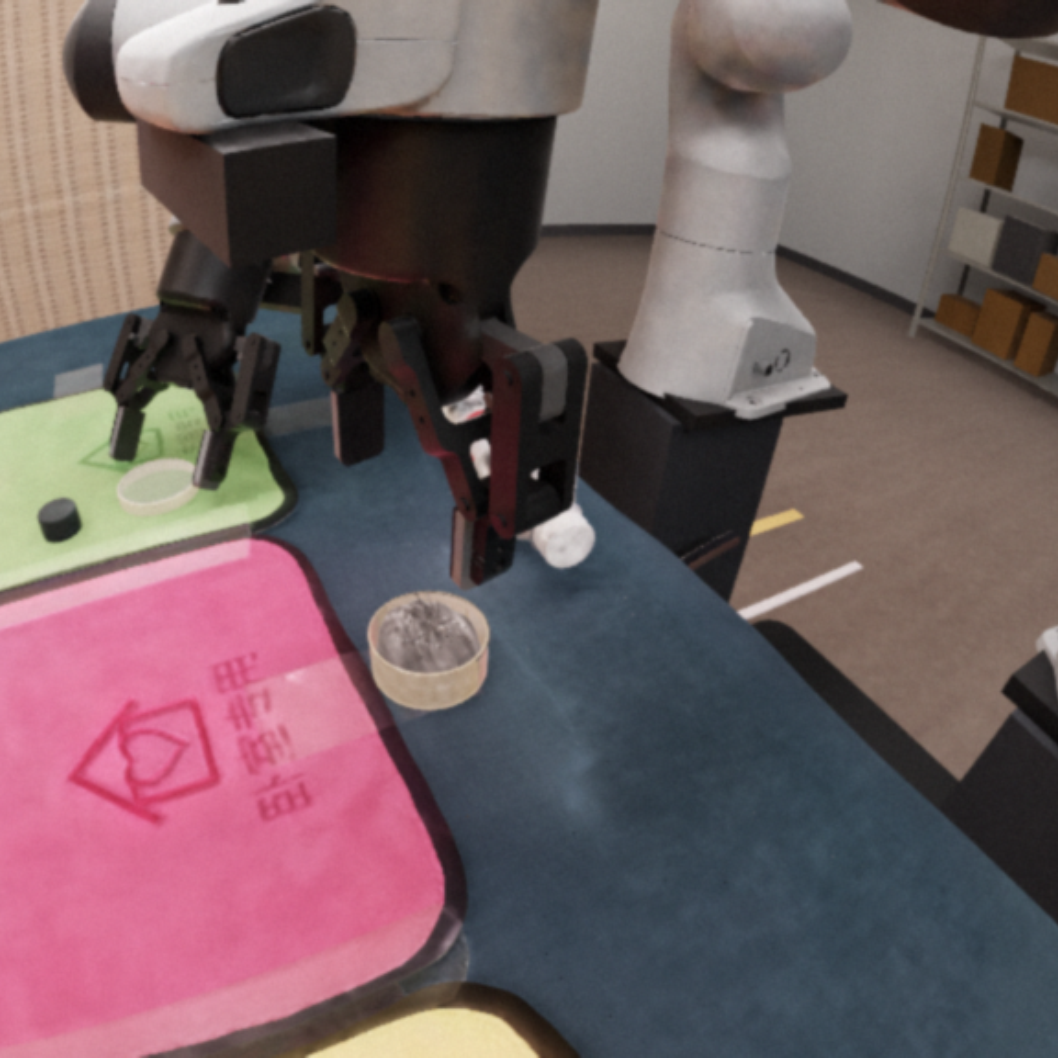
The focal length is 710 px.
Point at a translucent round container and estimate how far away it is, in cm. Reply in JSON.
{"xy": [441, 629], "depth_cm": 33.3}
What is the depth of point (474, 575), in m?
0.252
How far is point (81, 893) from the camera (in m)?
0.216
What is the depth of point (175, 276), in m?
0.394
